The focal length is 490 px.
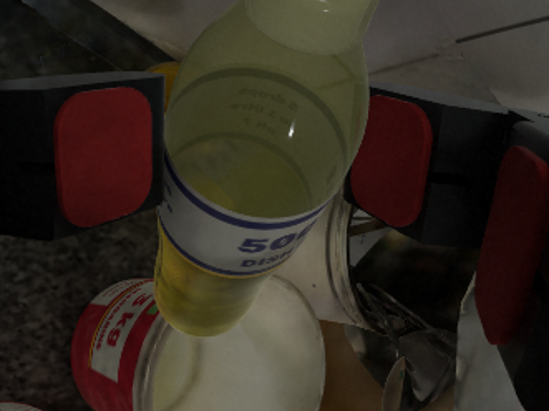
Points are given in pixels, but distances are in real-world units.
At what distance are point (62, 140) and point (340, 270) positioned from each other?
0.379 meters

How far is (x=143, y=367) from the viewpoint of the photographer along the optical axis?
0.305m

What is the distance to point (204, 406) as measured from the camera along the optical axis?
0.477 meters

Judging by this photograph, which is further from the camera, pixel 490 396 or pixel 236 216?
pixel 490 396

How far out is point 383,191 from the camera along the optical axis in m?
0.137

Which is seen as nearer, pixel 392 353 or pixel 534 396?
pixel 534 396

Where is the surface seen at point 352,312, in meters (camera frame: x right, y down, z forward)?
(0.077, 0.104, 0.472)

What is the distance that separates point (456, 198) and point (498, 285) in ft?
0.150

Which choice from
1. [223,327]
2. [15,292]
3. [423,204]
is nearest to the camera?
[423,204]

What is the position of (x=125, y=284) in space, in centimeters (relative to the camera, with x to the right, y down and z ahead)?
(-14.2, 7.5, 45.1)

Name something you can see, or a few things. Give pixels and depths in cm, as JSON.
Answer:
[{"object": "yellow dish soap bottle", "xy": [292, 149], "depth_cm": 11.3}]

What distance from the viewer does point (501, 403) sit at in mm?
183

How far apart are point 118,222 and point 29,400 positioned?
0.649 ft

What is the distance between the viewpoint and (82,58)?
1.516 feet

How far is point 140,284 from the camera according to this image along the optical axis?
43.2 centimetres

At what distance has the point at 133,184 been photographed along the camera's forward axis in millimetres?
128

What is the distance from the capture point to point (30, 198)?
10.9cm

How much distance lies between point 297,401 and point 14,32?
44.2cm
